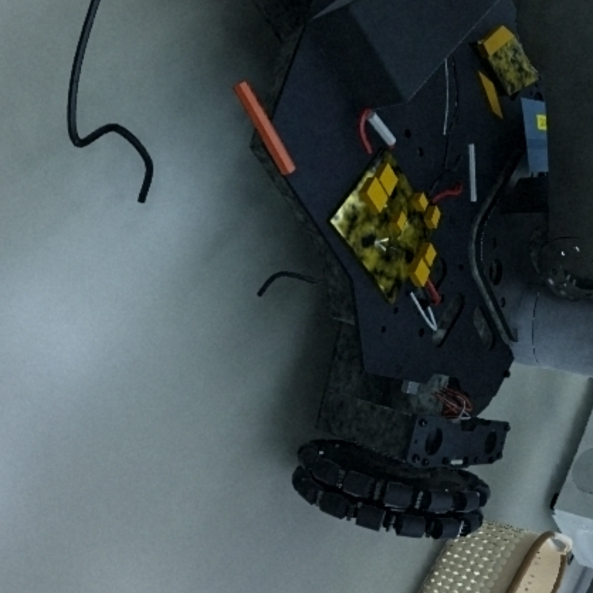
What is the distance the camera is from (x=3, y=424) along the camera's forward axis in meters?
0.351

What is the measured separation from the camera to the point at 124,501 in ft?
1.370

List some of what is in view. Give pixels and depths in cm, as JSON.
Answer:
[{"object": "beige basket", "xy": [511, 545], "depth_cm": 67.1}]

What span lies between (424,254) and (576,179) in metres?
0.143

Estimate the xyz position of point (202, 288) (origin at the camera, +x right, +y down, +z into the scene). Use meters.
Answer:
(-0.082, -0.007, 0.456)

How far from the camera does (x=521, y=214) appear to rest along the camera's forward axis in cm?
47.4

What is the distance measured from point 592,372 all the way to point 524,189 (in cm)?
20.0

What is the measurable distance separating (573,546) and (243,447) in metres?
1.079

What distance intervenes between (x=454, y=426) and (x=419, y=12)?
1.091ft

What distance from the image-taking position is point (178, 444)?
450 millimetres

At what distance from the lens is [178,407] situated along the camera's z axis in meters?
0.448

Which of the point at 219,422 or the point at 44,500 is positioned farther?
the point at 219,422

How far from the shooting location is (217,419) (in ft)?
1.559

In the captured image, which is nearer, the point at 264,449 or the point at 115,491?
the point at 115,491

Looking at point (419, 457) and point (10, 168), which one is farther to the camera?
point (419, 457)

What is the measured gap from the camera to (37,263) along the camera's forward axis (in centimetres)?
36.3

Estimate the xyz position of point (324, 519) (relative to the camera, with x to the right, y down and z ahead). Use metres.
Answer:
(0.032, 0.257, 0.575)

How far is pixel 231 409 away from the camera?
48.5 cm
